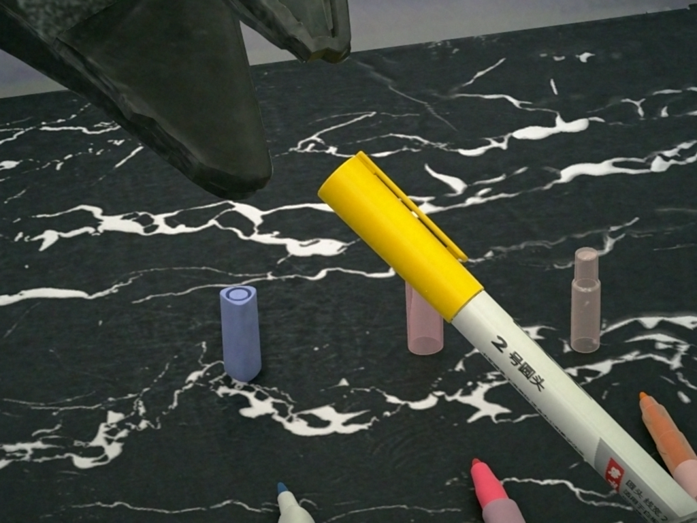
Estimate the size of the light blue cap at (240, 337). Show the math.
Real span ≈ 3.2 cm
Edge pixels: (237, 286), (243, 381)
Apparent span = √((243 − 237)² + (381 − 286)²) = 95 px
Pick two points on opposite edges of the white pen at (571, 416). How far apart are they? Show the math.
Real span ≈ 1.0 cm
Edge pixels: (557, 431), (591, 397)
Apparent span = √((591 − 557)² + (431 − 397)²) = 48 px
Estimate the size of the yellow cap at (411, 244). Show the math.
Real span ≈ 4.0 cm
Edge pixels: (336, 169), (468, 301)
Apparent span = √((468 − 336)² + (301 − 169)²) = 187 px
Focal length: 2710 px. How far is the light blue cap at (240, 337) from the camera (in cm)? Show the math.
Distance from the camera = focal length × real span ÷ apparent span = 2710 × 3.2 ÷ 95 = 91.3 cm
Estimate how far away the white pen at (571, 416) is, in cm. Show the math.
Distance from the camera = focal length × real span ÷ apparent span = 2710 × 1.0 ÷ 48 = 56.5 cm
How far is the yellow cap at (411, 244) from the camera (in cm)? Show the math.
Distance from the camera = focal length × real span ÷ apparent span = 2710 × 4.0 ÷ 187 = 58.0 cm
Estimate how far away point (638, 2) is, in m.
1.135
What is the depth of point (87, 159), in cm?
101.9
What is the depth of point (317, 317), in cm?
92.0
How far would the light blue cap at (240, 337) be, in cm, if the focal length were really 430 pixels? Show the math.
Distance from the camera = focal length × real span ÷ apparent span = 430 × 3.2 ÷ 95 = 14.5 cm
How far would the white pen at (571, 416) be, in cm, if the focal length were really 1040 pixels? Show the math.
Distance from the camera = focal length × real span ÷ apparent span = 1040 × 1.0 ÷ 48 = 21.7 cm
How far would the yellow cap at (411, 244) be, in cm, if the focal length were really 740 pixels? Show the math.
Distance from the camera = focal length × real span ÷ apparent span = 740 × 4.0 ÷ 187 = 15.8 cm
